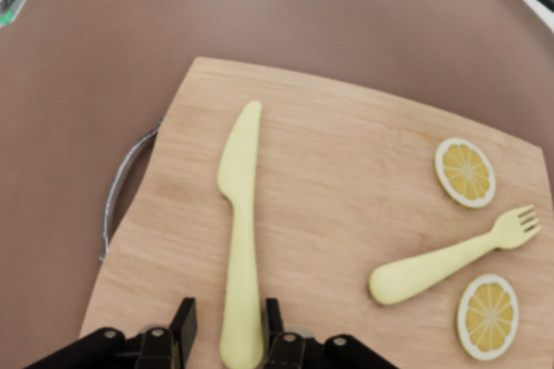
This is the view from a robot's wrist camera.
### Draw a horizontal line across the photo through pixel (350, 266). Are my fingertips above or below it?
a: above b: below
b

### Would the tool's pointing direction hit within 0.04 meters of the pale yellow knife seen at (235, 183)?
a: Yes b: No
b

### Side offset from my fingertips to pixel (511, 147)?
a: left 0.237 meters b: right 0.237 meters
b

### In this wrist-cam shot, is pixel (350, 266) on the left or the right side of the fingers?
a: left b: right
b

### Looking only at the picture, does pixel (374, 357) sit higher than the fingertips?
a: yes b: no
b

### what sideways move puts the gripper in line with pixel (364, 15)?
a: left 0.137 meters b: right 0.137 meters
b

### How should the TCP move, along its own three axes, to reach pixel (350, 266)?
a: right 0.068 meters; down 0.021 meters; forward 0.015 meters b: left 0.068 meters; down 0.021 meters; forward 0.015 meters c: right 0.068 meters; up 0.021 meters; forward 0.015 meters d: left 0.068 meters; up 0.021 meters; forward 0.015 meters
c

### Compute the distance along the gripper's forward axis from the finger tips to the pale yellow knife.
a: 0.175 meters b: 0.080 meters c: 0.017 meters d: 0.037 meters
d

